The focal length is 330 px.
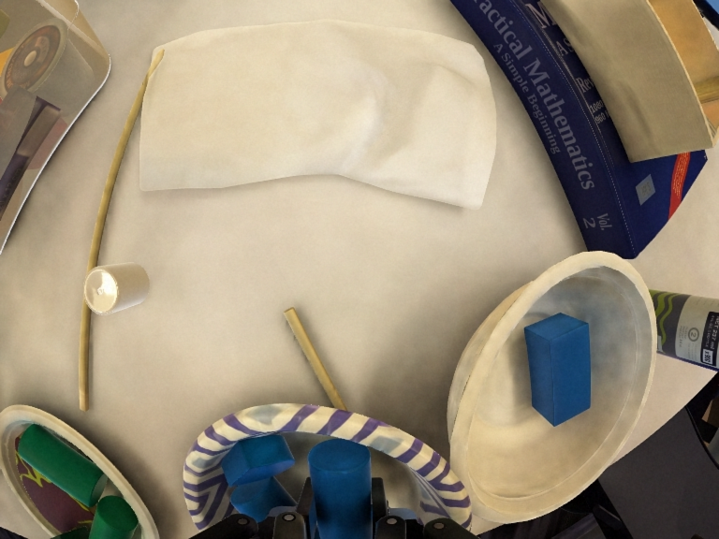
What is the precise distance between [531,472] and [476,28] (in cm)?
28.9

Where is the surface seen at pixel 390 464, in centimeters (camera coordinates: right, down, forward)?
(1.7, 10.3, 15.5)

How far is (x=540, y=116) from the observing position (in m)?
0.173

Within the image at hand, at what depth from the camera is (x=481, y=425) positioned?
18.2cm

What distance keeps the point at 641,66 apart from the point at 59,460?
393mm

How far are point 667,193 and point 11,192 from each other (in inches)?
16.41

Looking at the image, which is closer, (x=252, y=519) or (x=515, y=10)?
(x=252, y=519)

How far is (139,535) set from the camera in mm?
143

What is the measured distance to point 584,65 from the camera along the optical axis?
13.7 cm

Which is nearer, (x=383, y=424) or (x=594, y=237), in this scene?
(x=383, y=424)

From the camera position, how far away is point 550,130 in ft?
0.563

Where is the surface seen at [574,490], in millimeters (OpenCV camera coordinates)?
(131, 135, 142)

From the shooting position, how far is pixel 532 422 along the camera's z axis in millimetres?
190

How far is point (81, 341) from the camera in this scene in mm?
138

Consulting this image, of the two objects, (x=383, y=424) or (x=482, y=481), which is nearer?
(x=383, y=424)

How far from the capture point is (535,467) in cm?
17.0

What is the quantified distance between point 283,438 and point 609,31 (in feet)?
0.896

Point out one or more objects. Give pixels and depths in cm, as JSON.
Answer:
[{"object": "white bowl", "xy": [535, 474], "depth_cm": 16.5}, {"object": "green cylinder", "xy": [86, 477], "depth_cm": 12.3}, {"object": "blue block", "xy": [558, 393], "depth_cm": 15.9}, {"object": "wooden stick", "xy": [97, 229], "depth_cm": 13.8}, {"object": "white napkin", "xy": [347, 99], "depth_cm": 14.6}]
